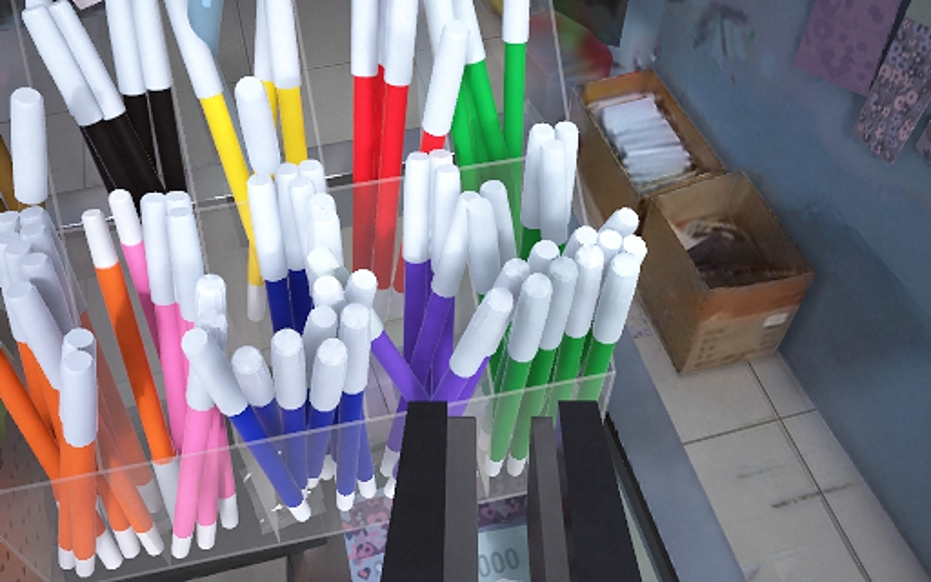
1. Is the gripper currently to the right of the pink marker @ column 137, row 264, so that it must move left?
yes
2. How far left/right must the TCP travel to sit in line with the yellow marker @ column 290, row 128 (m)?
0.068 m to the left
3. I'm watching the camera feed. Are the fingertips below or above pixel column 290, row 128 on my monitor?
below
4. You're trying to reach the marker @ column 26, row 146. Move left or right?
left
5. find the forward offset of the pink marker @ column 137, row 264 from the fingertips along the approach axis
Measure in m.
around 0.174 m
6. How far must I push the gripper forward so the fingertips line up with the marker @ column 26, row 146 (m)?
around 0.168 m
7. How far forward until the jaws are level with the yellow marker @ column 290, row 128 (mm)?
around 225 mm
